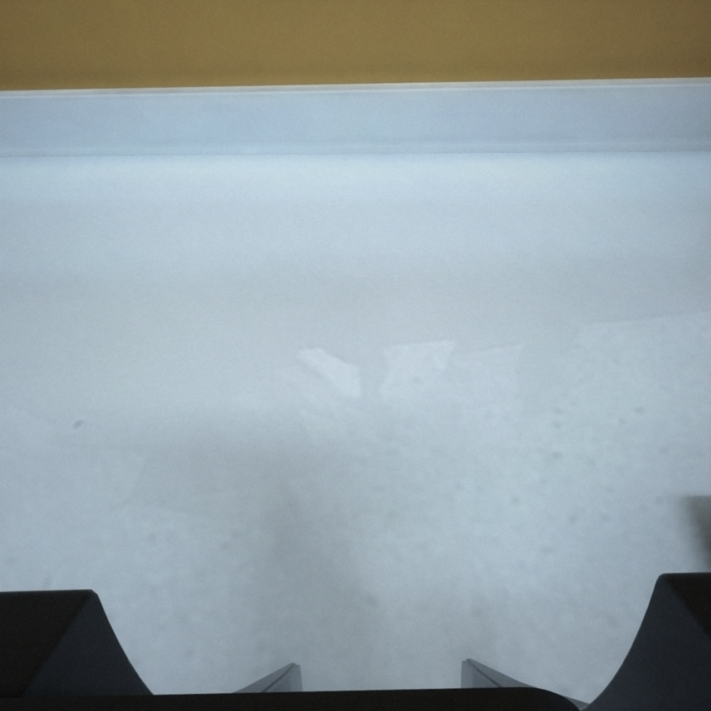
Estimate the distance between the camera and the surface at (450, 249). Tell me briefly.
Around 38.1 cm.
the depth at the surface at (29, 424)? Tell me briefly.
It's 28.8 cm away.
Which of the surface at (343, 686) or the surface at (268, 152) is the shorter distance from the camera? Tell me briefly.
The surface at (343, 686), by the look of it.
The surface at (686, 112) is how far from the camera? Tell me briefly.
Maybe 45.0 cm.
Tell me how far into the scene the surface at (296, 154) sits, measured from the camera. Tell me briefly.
Estimated at 48.7 cm.
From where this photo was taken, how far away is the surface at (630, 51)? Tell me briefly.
About 43.5 cm.
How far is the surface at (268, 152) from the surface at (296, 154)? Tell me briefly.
Roughly 2.5 cm.
